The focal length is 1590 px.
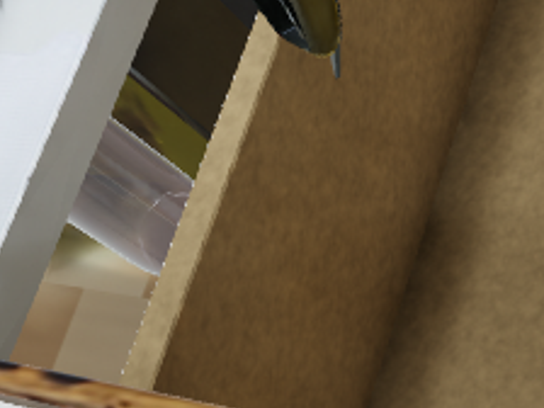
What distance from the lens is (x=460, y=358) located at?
38.4 centimetres

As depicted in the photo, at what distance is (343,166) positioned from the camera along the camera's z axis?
374 mm

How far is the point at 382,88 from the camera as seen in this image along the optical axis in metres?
0.384

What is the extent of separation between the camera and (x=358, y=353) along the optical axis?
0.386 m

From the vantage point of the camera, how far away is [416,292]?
0.399m

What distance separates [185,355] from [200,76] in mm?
887

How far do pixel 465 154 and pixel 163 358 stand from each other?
0.116 m

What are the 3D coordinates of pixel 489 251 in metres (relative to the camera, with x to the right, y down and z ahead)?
(0.054, 0.012, 0.392)

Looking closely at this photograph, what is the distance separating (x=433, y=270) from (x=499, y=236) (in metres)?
0.019

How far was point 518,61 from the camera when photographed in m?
0.413

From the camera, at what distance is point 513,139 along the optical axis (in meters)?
0.403

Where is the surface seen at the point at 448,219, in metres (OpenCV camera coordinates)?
(0.045, 0.004, 0.403)

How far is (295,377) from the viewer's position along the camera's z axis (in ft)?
1.202

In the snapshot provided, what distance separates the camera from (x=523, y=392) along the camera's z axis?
37.1 cm

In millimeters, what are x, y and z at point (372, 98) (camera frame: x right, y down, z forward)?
(24, -25, 381)
